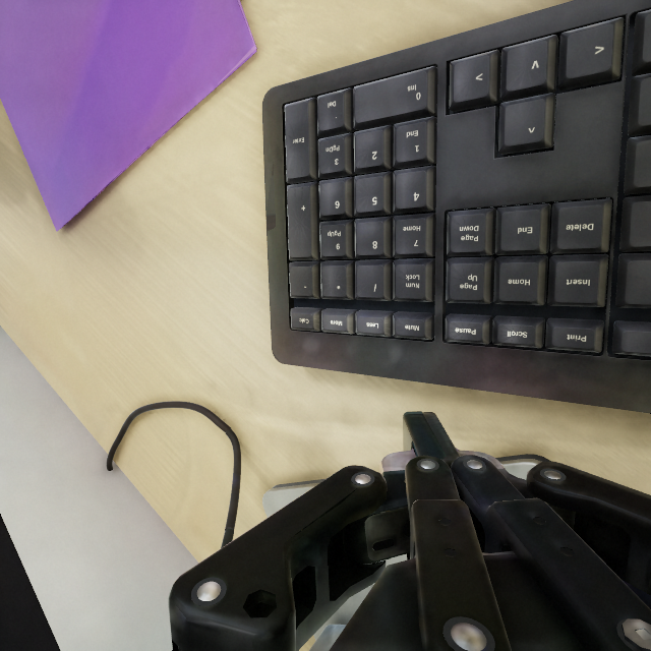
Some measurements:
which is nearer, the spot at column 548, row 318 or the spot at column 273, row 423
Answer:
The spot at column 548, row 318 is the nearer one.
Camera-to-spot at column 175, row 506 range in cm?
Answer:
It's roughly 37.5cm from the lens.
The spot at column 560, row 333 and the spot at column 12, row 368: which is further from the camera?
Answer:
It's the spot at column 12, row 368.
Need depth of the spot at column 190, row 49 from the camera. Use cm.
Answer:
The depth is 25.7cm.
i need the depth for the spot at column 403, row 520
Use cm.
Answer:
It's roughly 11.4cm from the lens.
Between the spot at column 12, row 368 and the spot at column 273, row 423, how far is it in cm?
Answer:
Just about 33.1cm.
